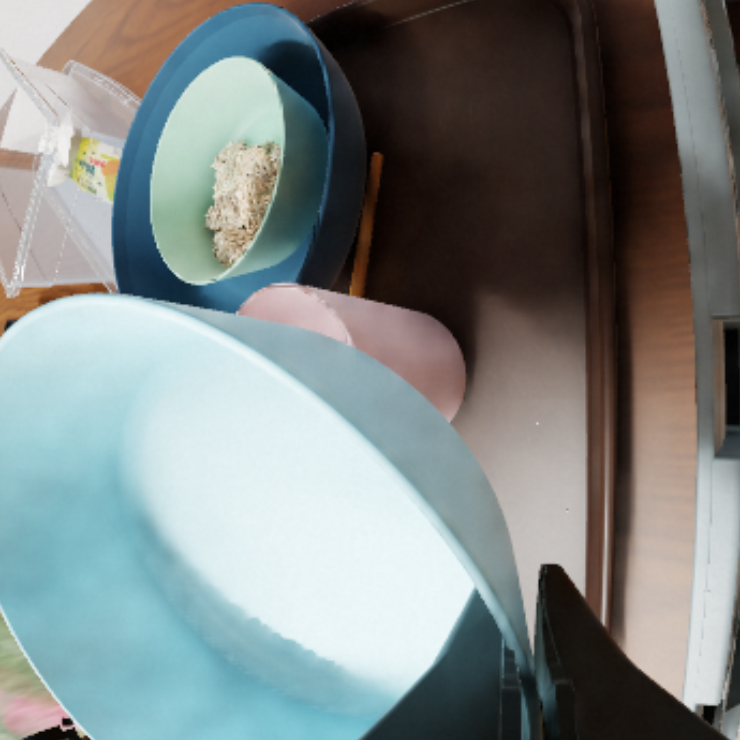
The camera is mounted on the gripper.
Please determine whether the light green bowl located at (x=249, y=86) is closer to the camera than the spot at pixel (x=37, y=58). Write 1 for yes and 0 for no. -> 1
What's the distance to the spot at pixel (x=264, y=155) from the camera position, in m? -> 0.290
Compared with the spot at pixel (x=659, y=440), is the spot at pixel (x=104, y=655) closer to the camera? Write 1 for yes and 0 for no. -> 1
